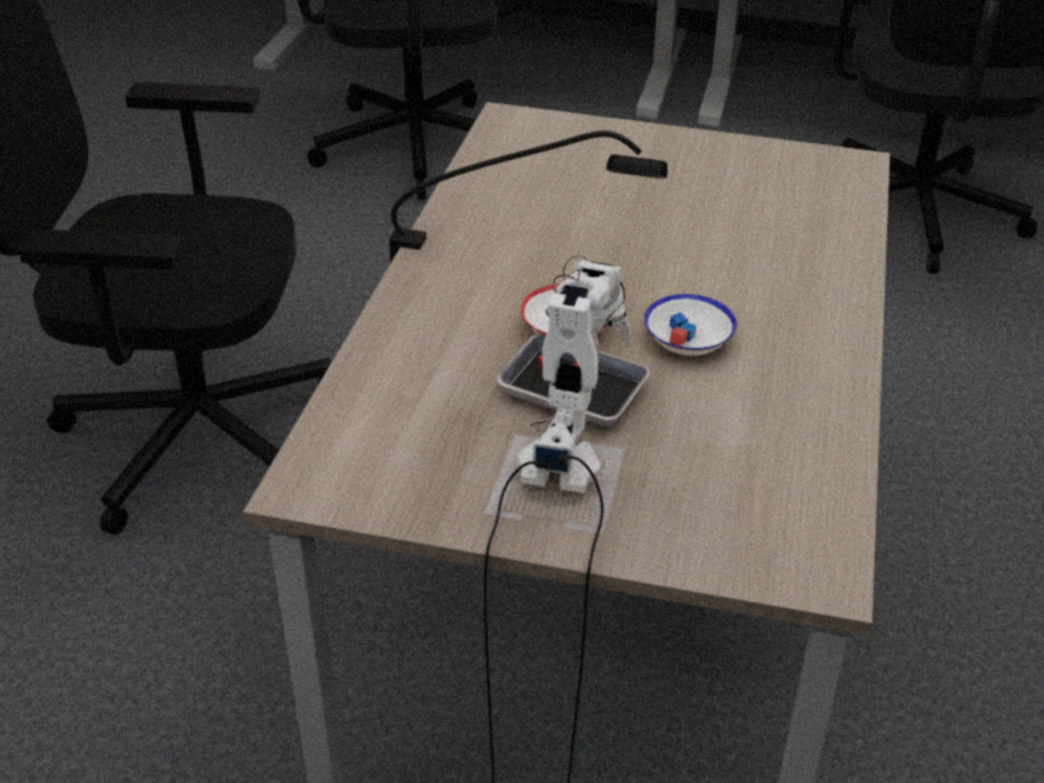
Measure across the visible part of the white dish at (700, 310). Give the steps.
Actual size: about 13.9 cm
Opposite edges: (645, 324), (736, 324)
Size in the image = 736 - 645 = 91 px
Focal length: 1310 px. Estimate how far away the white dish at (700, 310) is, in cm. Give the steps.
Depth = focal length * actual size / size in the image = 1310 * 13.9 / 91 = 200.1 cm
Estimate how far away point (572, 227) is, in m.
2.252
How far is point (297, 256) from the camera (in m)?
3.478
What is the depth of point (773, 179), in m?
2.410
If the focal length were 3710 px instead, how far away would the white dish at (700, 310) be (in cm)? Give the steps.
Depth = focal length * actual size / size in the image = 3710 * 13.9 / 91 = 566.7 cm
